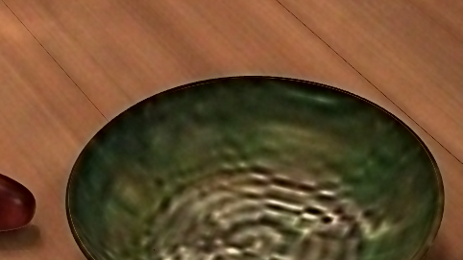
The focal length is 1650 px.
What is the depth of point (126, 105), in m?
1.028
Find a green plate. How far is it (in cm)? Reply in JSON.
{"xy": [217, 184], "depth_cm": 94.3}
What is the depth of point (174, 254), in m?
0.902
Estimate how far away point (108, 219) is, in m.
0.908
